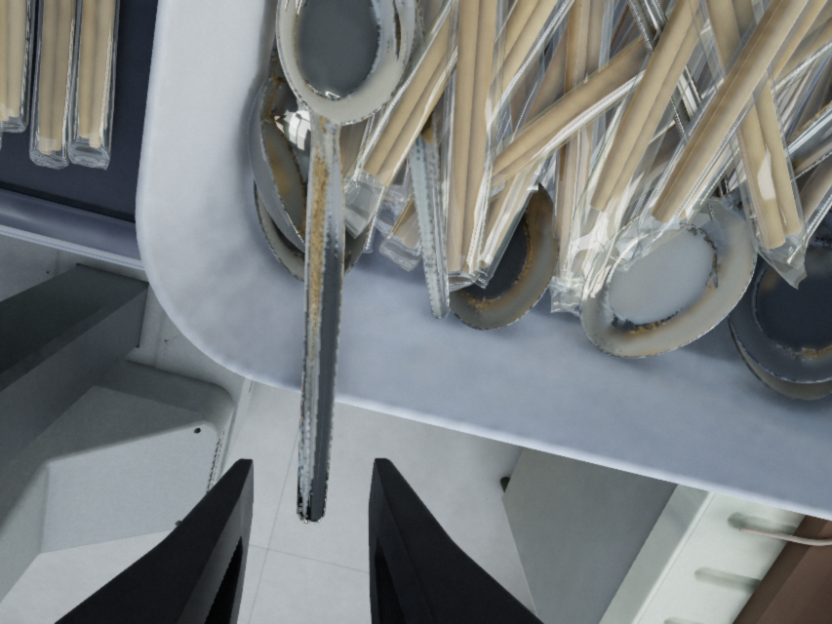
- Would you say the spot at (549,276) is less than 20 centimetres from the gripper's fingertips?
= yes
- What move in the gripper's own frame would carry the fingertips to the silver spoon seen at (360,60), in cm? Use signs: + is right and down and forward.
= [1.3, -7.7, 10.2]
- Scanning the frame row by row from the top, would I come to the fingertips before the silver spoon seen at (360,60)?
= no
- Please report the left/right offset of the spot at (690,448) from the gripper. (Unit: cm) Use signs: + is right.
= 9.6
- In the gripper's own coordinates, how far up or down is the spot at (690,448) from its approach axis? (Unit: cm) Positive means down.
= 1.2
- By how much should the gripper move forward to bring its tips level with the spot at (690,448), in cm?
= 2.4
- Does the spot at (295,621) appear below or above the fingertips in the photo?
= below
